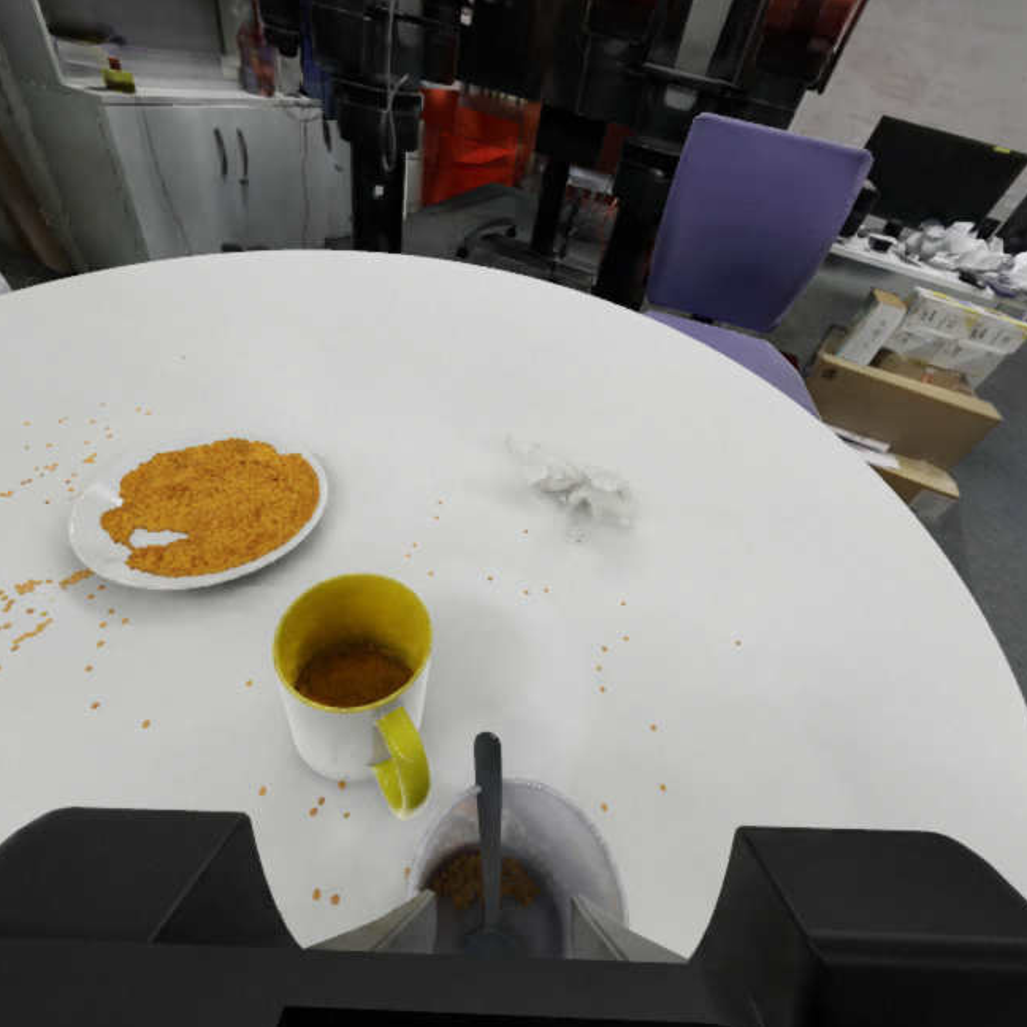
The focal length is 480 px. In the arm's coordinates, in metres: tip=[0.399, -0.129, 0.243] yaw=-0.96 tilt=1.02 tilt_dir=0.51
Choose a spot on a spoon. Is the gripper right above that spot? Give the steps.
Spoon: at (487, 748)
Going straight down, the gripper lands at: (447, 961)
Error right in the image ≈ 0.000 m
Error up in the image ≈ 0.058 m
Image right, in the arm's axes = (cos(yaw), sin(yaw)) = (cos(-0.96), sin(-0.96)) = (0.574, -0.819)
Image up, in the arm's axes = (-sin(yaw), cos(yaw)) = (0.819, 0.574)
Move = error right × image right + error up × image up = 0.000 × (0.574, -0.819) + 0.058 × (0.819, 0.574) = (0.048, 0.033) m
Goal = tip + move = (0.399, -0.129) + (0.048, 0.033) = (0.447, -0.096) m
Distance to move = √(0.048² + 0.033²) = 0.058 m
Lined up (within 0.02 m)? 0.058 ≥ 0.02, so no
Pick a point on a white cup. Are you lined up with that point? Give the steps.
White cup: at (335, 677)
Going straight down, the gripper lands at: (447, 961)
Error right in the image ≈ -0.087 m
Error up in the image ≈ 0.122 m
Image right, in the arm's axes = (cos(yaw), sin(yaw)) = (cos(-0.96), sin(-0.96)) = (0.574, -0.819)
Image up, in the arm's axes = (-sin(yaw), cos(yaw)) = (0.819, 0.574)
Move = error right × image right + error up × image up = -0.087 × (0.574, -0.819) + 0.122 × (0.819, 0.574) = (0.050, 0.141) m
Goal = tip + move = (0.399, -0.129) + (0.050, 0.141) = (0.449, 0.012) m
Distance to move = √(0.050² + 0.141²) = 0.150 m
Lined up (within 0.02 m)? 0.150 ≥ 0.02, so no
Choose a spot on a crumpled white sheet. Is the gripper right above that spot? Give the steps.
Crumpled white sheet: at (584, 484)
Going straight down, the gripper lands at: (447, 961)
Error right in the image ≈ 0.098 m
Error up in the image ≈ 0.347 m
Image right, in the arm's axes = (cos(yaw), sin(yaw)) = (cos(-0.96), sin(-0.96)) = (0.574, -0.819)
Image up, in the arm's axes = (-sin(yaw), cos(yaw)) = (0.819, 0.574)
Move = error right × image right + error up × image up = 0.098 × (0.574, -0.819) + 0.347 × (0.819, 0.574) = (0.340, 0.119) m
Goal = tip + move = (0.399, -0.129) + (0.340, 0.119) = (0.739, -0.010) m
Distance to move = √(0.340² + 0.119²) = 0.360 m
Lined up (within 0.02 m)? 0.360 ≥ 0.02, so no
